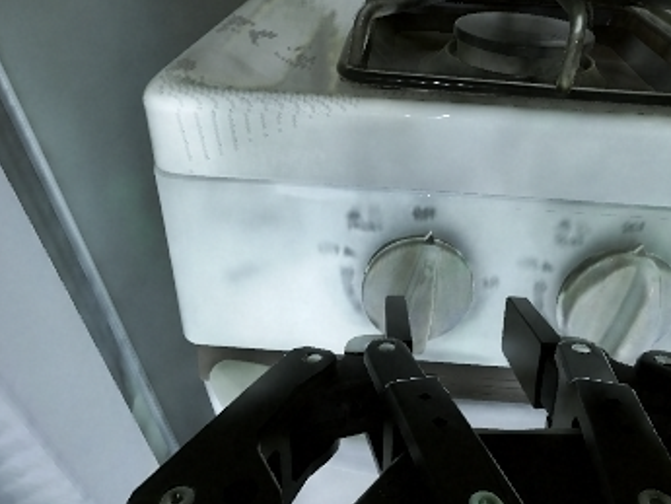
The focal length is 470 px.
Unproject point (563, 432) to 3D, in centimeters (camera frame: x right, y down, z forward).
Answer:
(4.6, 3.7, 9.0)

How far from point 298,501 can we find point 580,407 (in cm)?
31.9

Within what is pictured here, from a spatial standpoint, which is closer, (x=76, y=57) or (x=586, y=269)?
(x=586, y=269)

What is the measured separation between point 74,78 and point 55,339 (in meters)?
0.108

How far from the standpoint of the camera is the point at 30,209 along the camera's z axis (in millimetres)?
198

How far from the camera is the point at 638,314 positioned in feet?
0.577

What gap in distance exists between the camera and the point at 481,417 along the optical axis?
26.0 cm

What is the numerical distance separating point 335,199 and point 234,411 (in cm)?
12.3

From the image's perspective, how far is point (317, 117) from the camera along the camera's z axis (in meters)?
0.192

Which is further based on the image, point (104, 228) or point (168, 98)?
point (104, 228)

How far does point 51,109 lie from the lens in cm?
20.0

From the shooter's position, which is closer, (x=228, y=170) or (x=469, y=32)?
(x=228, y=170)

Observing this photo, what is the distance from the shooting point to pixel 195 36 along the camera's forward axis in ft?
1.062

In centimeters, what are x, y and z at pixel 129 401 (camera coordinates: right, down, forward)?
(-11.4, 8.5, 27.6)

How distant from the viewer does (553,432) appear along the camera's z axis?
9.0 centimetres

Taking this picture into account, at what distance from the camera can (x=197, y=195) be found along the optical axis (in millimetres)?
213

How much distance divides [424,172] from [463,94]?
6.0 cm
